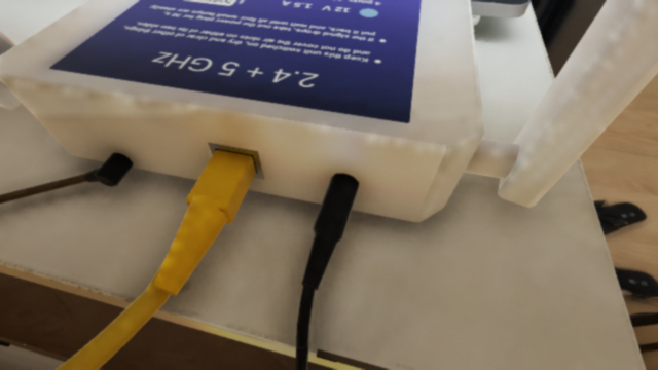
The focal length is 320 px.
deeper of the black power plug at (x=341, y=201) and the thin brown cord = The thin brown cord
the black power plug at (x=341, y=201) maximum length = 3.3 cm
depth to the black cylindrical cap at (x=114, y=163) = 11.0 cm
